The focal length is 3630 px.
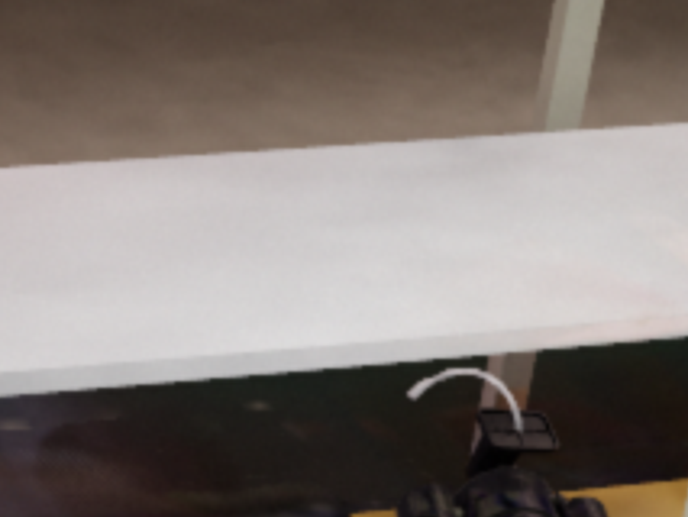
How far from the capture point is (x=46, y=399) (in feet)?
12.682

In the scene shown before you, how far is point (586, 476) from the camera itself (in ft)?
12.716

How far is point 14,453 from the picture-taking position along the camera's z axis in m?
3.769

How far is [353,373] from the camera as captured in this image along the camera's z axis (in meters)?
3.991

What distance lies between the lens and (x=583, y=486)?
12.661 ft

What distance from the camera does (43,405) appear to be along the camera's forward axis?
385.4 cm

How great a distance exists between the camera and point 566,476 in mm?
3871

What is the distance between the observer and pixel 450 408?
395.5 cm

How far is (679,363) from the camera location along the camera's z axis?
410.2cm
